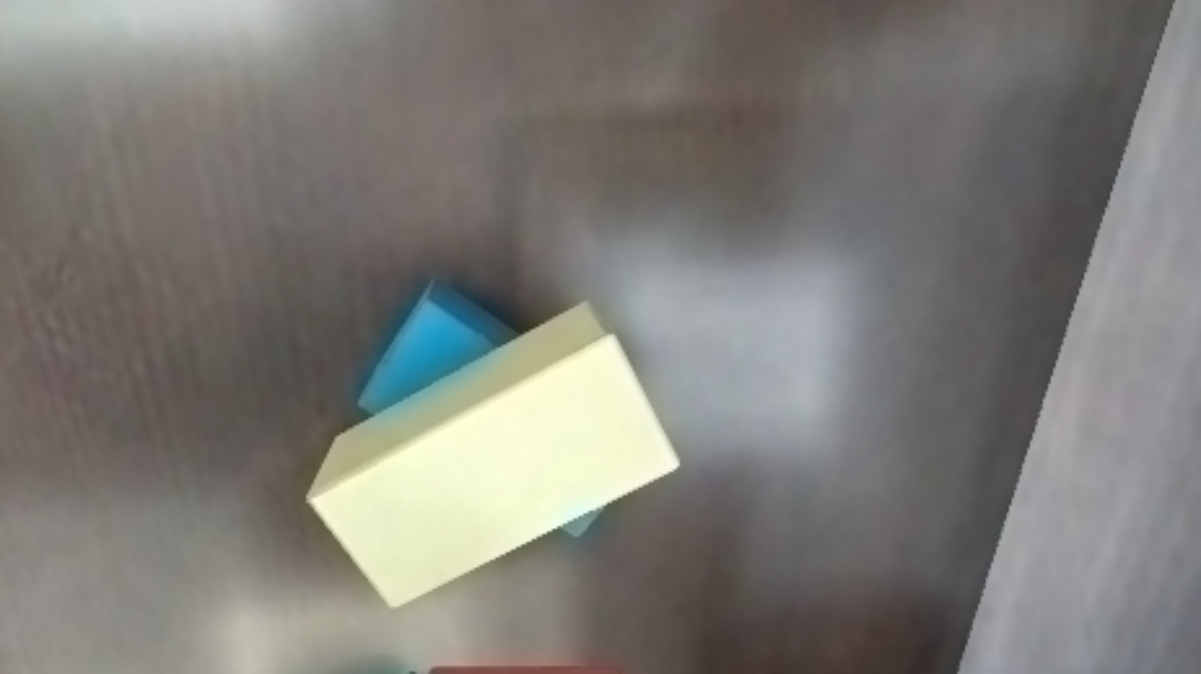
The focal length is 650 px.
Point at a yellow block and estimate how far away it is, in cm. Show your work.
Position in the image: (577, 408)
Edges: (332, 533), (637, 381)
Span in the image = sqrt((637 - 332)**2 + (533 - 381)**2) = 341 px
True span ~ 6.0 cm
Distance from the camera = focal length * true span / span in the image = 650 * 6.0 / 341 = 11.4 cm
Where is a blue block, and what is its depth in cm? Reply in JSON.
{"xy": [403, 374], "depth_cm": 13.6}
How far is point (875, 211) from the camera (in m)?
0.154
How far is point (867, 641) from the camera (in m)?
0.200
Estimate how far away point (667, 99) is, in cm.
14.4
